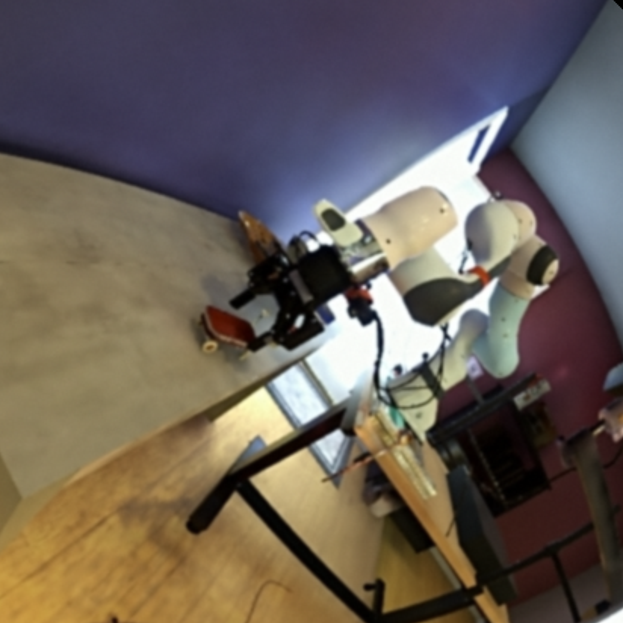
**Checking: how far is the red toy wagon near (221, 325) from my camera right now?**
Approx. 476mm.

**Any idea how far pixel (369, 58) is from the red toy wagon near (221, 325)?**
Approx. 690mm.

**Looking at this photo, would you say pixel (422, 410) is nearer to the camera than pixel (402, 242)? Yes or no?**
No.

**hey which is further back, pixel (351, 162) or pixel (127, 605)**
Pixel (351, 162).

**Seen from the camera, which is farther off, pixel (85, 206) or pixel (369, 58)?**
Pixel (369, 58).

**What's the depth of pixel (248, 493) in this frame?**
Approx. 1165mm.

**Any idea how far pixel (402, 242) is from pixel (422, 410)?**
Approx. 672mm.

